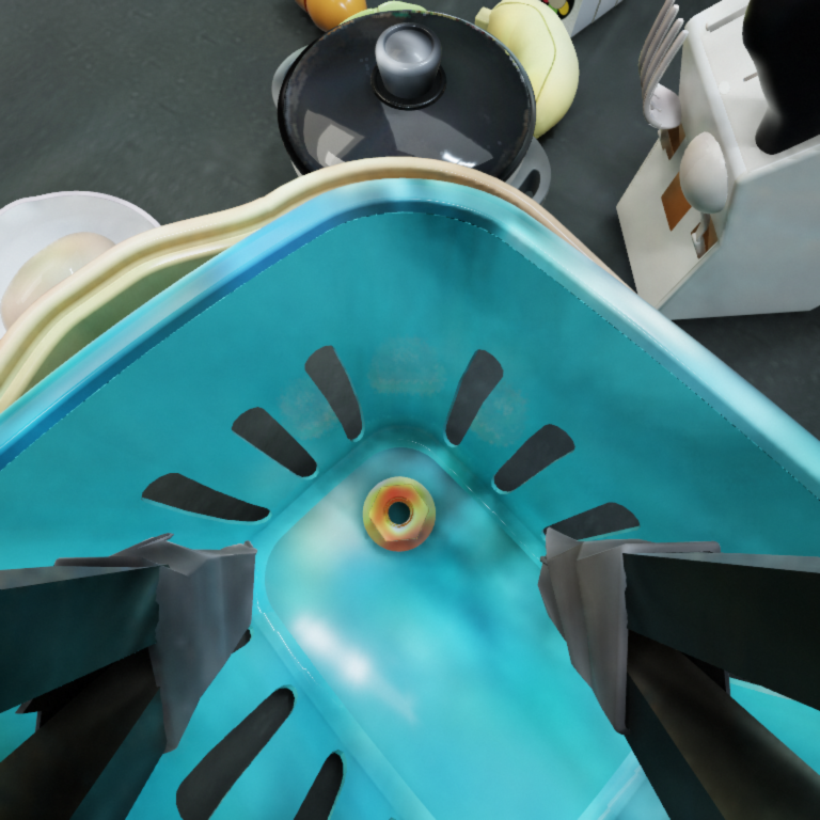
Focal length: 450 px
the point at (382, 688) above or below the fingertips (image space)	Below.
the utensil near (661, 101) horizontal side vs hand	Right.
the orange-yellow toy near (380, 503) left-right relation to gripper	Left.
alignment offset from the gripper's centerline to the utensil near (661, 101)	Right: 4 in, then up: 5 in.
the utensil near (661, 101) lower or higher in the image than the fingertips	Higher.
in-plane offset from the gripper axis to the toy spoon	Right: 4 in, then up: 4 in.
